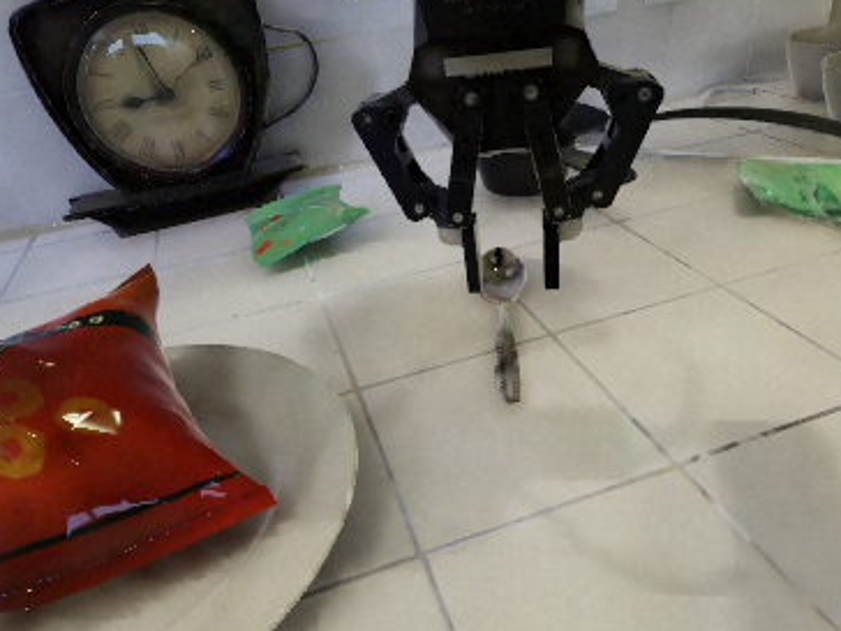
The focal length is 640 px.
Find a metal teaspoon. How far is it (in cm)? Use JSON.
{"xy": [497, 287], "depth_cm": 40.0}
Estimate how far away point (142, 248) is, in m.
0.531
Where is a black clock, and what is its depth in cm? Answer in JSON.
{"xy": [197, 65], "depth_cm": 51.0}
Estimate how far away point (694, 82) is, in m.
0.734
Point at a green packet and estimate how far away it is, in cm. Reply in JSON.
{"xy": [835, 186], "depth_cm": 44.8}
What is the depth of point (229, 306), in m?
0.426
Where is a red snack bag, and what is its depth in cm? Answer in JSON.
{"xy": [1, 438], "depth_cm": 20.0}
